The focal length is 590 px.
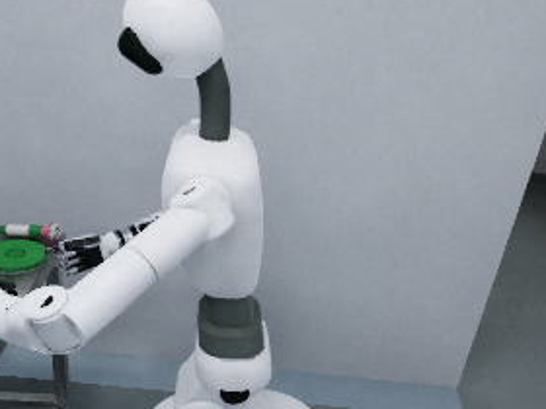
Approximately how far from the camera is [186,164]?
3.644 feet

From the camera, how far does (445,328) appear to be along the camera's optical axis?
86.78 inches

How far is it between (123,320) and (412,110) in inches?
51.28

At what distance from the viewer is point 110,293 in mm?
904

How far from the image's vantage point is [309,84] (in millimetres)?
1855

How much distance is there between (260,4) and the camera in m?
1.770

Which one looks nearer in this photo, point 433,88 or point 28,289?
point 28,289

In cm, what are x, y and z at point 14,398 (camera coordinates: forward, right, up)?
(182.1, -79.2, -59.9)

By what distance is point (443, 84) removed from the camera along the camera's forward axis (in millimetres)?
1837

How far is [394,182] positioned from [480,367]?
3.510 feet

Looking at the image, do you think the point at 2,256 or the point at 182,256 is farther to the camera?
the point at 2,256

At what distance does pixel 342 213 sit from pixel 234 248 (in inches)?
35.53

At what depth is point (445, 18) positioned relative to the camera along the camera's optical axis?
1.761m

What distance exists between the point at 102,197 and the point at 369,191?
904 millimetres

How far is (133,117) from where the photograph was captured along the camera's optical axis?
1919 millimetres

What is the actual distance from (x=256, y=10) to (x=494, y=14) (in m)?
0.705

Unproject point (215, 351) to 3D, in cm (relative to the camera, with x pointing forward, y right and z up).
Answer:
(133.2, -13.1, -33.8)

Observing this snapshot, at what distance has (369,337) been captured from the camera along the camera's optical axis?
7.326 ft

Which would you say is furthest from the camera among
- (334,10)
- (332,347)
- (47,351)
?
(332,347)

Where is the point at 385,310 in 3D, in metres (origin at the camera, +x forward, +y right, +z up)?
(2.180, 0.428, -0.405)

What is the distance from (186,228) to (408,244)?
49.17 inches

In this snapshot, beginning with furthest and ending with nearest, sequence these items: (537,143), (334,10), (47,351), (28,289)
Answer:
1. (537,143)
2. (334,10)
3. (28,289)
4. (47,351)

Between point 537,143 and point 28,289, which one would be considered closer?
point 28,289
